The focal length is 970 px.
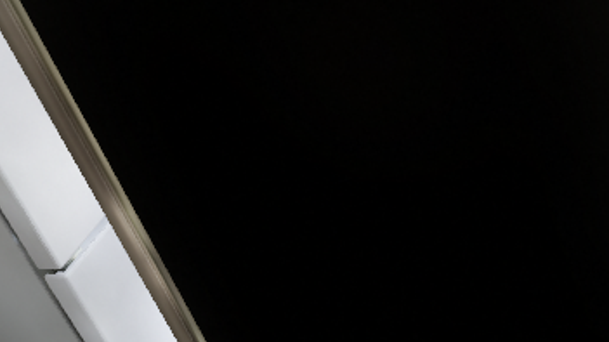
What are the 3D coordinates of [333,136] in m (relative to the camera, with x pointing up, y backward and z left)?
(0.023, -0.664, -0.020)

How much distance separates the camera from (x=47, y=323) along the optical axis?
5.932 feet

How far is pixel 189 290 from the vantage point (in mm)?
826

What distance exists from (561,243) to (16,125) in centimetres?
117.2

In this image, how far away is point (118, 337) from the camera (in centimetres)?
179.0

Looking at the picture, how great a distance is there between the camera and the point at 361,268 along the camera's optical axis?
730mm

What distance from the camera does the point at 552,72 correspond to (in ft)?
1.875

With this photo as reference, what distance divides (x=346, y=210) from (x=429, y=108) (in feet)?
0.384

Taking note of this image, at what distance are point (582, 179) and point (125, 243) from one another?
0.398 metres

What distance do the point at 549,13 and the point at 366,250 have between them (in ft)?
0.792

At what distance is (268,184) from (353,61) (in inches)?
5.36

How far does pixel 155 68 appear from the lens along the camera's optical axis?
0.689 metres

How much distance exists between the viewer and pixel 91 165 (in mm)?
796

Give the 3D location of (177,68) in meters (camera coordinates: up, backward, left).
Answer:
(0.071, -0.681, 0.088)

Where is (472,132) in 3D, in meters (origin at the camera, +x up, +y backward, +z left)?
(0.024, -0.618, -0.108)

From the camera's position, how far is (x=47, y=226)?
1658 millimetres

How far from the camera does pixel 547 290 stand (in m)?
0.673
